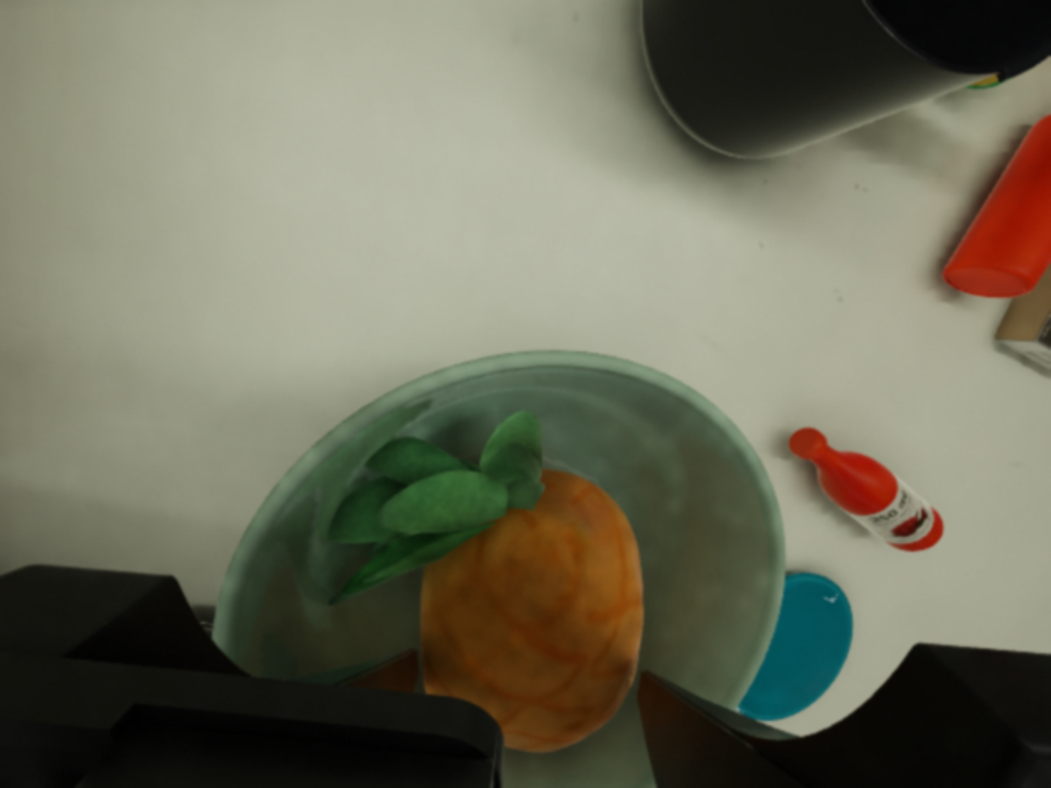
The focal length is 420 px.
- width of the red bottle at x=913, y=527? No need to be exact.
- 3 cm.
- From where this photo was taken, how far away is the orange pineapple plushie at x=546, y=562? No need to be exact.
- 12 cm.
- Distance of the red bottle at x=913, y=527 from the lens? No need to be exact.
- 23 cm.
